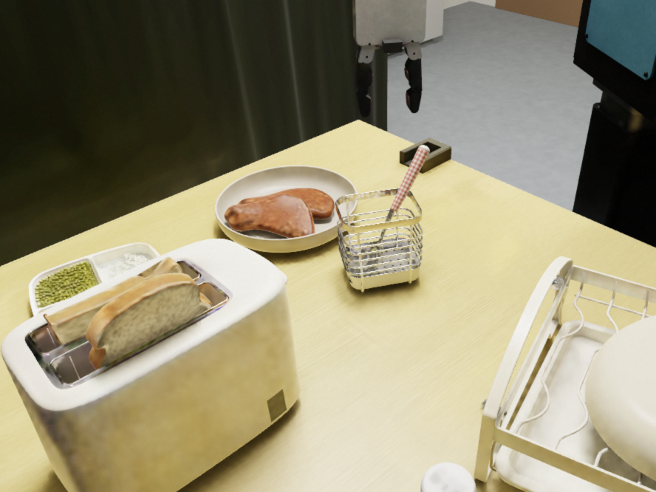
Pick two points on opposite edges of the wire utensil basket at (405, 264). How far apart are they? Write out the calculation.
Real span ~ 10.8 cm
Edges: (339, 245), (422, 234)
Apparent span = sqrt((422 - 339)**2 + (245 - 234)**2) = 84 px
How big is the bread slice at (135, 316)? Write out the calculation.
Real span ~ 9.0 cm
Edges: (89, 342), (197, 284)
Apparent span = sqrt((197 - 89)**2 + (342 - 284)**2) = 123 px
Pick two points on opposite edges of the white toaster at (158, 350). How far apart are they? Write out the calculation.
Real span ~ 19.6 cm
Edges: (121, 273), (214, 465)
Apparent span = sqrt((214 - 121)**2 + (465 - 273)**2) = 213 px
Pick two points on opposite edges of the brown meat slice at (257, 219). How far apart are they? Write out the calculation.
Real span ~ 12.3 cm
Edges: (228, 223), (311, 212)
Apparent span = sqrt((311 - 228)**2 + (223 - 212)**2) = 84 px
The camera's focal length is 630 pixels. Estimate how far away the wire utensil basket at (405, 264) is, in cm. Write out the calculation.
Depth = focal length * real span / apparent span = 630 * 10.8 / 84 = 81.0 cm
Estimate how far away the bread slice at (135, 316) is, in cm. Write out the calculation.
Depth = focal length * real span / apparent span = 630 * 9.0 / 123 = 46.1 cm
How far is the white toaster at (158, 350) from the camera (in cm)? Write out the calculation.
Depth = focal length * real span / apparent span = 630 * 19.6 / 213 = 58.0 cm
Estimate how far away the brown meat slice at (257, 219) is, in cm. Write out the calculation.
Depth = focal length * real span / apparent span = 630 * 12.3 / 84 = 92.2 cm
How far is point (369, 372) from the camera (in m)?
0.70
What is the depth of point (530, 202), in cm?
97.8
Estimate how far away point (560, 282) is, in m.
0.69
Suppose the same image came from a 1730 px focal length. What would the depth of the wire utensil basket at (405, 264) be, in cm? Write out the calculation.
Depth = focal length * real span / apparent span = 1730 * 10.8 / 84 = 222.4 cm
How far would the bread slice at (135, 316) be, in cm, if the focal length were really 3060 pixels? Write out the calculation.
Depth = focal length * real span / apparent span = 3060 * 9.0 / 123 = 223.9 cm
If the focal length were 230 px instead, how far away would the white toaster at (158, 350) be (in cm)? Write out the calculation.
Depth = focal length * real span / apparent span = 230 * 19.6 / 213 = 21.2 cm
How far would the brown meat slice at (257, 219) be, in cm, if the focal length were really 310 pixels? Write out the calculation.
Depth = focal length * real span / apparent span = 310 * 12.3 / 84 = 45.4 cm
